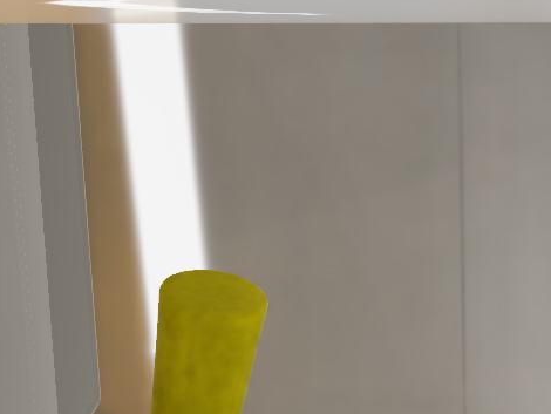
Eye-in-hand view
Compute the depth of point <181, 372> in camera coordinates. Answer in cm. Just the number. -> 12.0
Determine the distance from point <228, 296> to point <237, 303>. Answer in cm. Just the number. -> 0.2
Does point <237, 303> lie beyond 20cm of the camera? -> No.
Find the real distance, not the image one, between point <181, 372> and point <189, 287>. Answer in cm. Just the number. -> 1.0
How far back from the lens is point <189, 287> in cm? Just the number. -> 12.2
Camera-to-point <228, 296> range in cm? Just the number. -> 12.2
